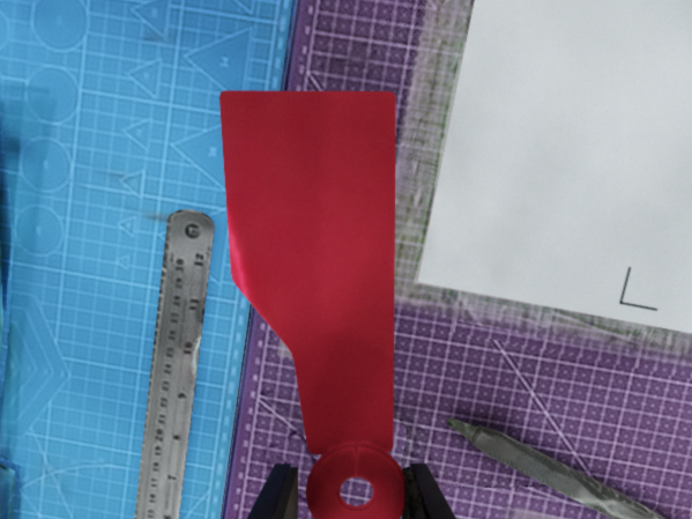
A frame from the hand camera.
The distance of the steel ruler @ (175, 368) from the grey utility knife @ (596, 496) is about two hundred forty-three millimetres.
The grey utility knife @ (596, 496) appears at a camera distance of two hundred fifty-three millimetres.
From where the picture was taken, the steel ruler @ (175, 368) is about two hundred sixty-five millimetres away.
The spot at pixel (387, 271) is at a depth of one hundred eighty-nine millimetres.
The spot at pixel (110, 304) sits two hundred sixty-four millimetres from the camera.
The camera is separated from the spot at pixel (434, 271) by two hundred fifty-one millimetres.
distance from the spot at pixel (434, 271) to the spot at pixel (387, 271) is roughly sixty-nine millimetres
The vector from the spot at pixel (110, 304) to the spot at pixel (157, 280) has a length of thirty-one millimetres.
